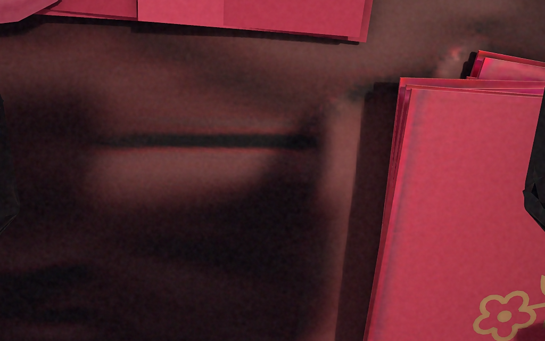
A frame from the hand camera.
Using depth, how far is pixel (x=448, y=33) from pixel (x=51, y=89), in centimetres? 12.6 centimetres
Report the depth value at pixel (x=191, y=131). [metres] 0.194 metres
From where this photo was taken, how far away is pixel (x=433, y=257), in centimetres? 18.2 centimetres
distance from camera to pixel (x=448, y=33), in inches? 7.1 inches
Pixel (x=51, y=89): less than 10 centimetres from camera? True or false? false
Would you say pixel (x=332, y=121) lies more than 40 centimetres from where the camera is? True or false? false
